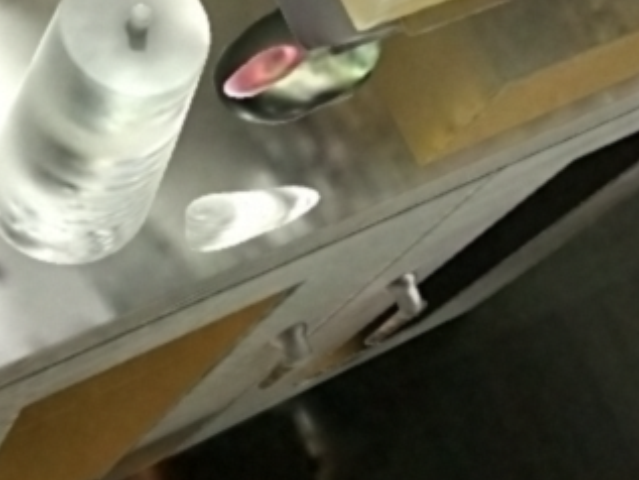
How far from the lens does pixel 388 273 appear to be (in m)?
1.18

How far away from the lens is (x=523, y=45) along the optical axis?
766 mm

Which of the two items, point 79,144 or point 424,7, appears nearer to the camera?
point 424,7

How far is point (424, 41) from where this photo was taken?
806 mm

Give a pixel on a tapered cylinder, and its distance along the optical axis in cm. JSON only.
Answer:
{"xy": [117, 41], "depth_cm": 62.1}

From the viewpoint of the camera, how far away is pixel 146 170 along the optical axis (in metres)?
0.70

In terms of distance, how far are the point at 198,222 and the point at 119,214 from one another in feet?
0.14

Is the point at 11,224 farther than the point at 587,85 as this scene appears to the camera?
No

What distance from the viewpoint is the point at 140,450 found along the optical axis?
1.57 metres

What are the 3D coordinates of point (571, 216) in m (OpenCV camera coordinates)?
(0.251, -0.023, 1.492)

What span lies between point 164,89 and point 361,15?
8.7cm

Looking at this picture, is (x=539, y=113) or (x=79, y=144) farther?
(x=539, y=113)

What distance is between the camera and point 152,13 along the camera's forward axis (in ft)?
2.07

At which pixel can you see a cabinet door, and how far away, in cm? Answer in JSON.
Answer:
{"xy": [85, 446], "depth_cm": 131.7}

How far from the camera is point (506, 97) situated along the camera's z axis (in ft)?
2.60

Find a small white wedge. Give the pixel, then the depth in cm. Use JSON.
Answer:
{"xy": [254, 216], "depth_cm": 74.8}

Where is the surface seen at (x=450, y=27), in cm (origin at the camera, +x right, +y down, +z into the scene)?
(6.8, -11.0, 77.8)

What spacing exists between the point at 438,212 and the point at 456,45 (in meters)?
0.24

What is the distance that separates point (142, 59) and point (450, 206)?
41.4 centimetres

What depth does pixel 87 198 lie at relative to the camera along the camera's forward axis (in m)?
0.71
